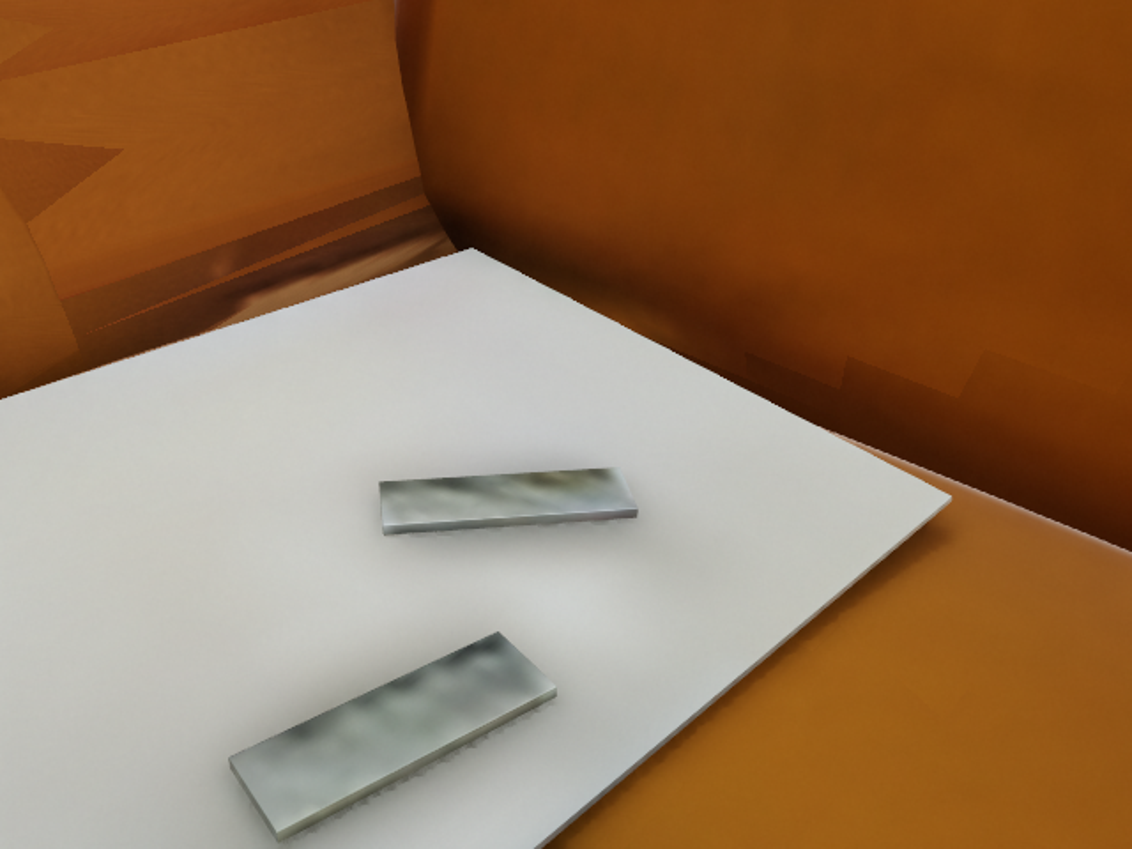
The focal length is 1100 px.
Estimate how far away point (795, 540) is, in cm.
26.7
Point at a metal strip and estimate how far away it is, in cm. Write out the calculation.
Location: (469, 690)
Edge pixels: (251, 801), (530, 661)
Span in pixels = √((530 - 251)² + (801 - 661)²) = 312 px
Real span ≈ 5.9 cm
Distance from the camera = focal length · real span / span in pixels = 1100 · 5.9 / 312 = 20.8 cm
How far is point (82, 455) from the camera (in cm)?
29.1
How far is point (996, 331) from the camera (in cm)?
31.1
